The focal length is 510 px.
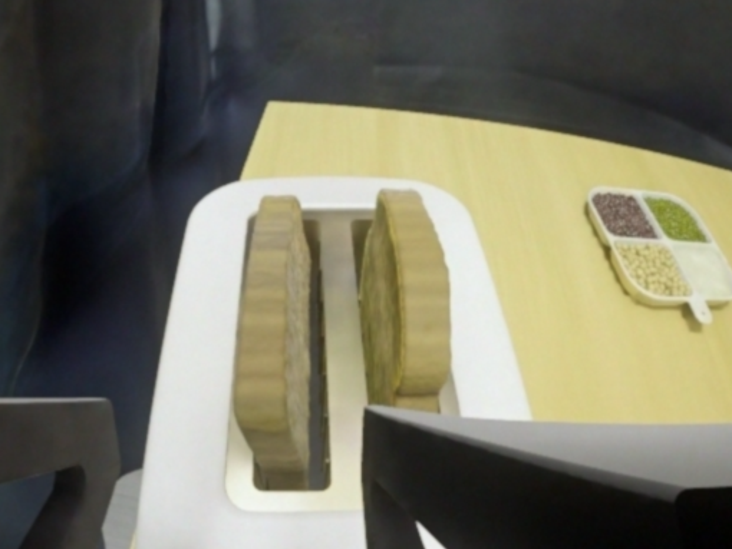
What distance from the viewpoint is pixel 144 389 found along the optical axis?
79.3cm

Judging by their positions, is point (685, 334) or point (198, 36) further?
point (198, 36)

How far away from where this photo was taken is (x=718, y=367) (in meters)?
0.400

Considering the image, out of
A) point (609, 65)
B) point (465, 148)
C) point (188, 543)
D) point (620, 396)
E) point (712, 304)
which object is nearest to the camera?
point (188, 543)

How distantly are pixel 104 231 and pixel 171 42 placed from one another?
0.273 m

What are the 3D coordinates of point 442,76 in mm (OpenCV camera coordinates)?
(132, -327, 801)

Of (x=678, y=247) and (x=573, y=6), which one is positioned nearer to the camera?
(x=678, y=247)

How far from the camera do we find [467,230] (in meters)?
0.239

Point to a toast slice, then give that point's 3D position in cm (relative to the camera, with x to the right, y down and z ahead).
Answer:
(282, 285), at (-2.6, 0.4, 15.9)

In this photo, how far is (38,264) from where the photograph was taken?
20.91 inches

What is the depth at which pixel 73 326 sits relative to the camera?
67.0cm

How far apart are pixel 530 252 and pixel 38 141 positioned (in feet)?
1.667

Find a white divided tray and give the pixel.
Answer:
(686, 261)

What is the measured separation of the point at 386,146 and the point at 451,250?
0.370 m

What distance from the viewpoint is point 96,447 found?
71 mm

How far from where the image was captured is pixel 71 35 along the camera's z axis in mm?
411

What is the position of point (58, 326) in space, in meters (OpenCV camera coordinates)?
(-0.448, 0.075, 0.648)

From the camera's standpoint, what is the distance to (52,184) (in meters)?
0.509

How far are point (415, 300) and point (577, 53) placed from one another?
77.5cm
